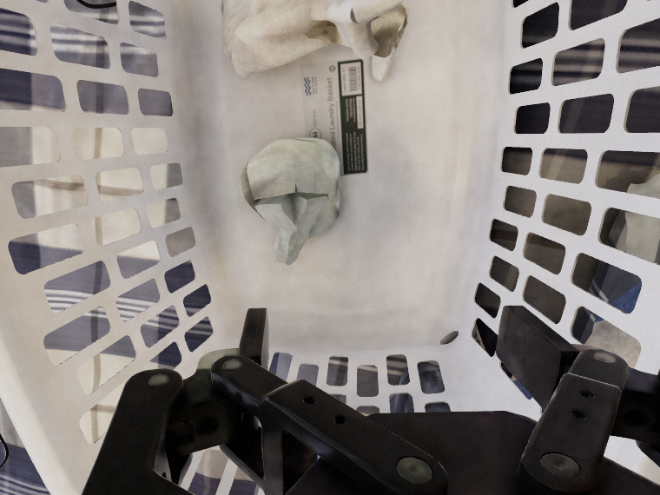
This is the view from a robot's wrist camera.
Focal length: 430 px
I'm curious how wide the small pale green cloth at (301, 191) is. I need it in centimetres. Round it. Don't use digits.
Nine centimetres
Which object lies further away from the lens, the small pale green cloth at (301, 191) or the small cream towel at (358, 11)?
The small pale green cloth
